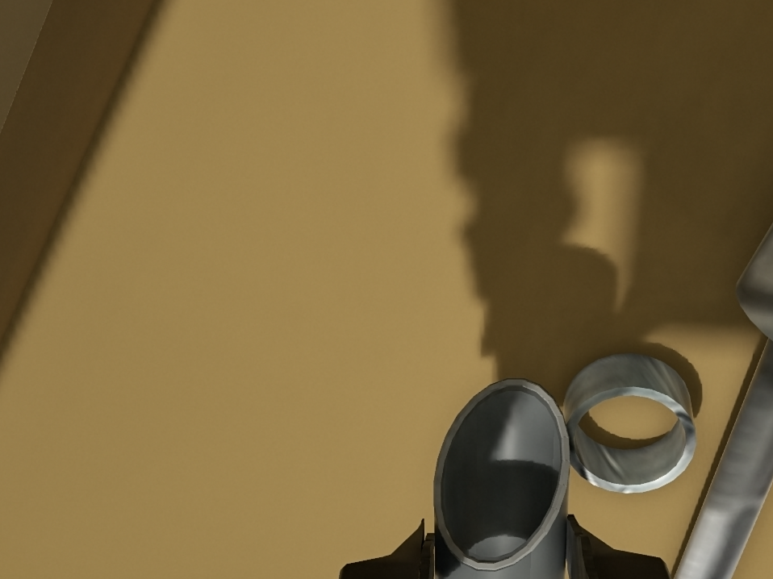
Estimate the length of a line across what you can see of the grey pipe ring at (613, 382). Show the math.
Real size ≈ 2.8 cm
Edges: (619, 354), (639, 492)
Apparent size = √((639 - 619)² + (492 - 354)²) = 139 px
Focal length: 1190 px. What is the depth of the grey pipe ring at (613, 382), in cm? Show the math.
Distance from the camera = focal length × real size / apparent size = 1190 × 2.8 / 139 = 24.0 cm
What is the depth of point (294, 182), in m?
0.225
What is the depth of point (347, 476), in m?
0.257
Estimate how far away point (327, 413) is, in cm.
25.0
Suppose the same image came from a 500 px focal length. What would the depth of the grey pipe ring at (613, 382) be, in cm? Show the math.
Distance from the camera = focal length × real size / apparent size = 500 × 2.8 / 139 = 10.1 cm
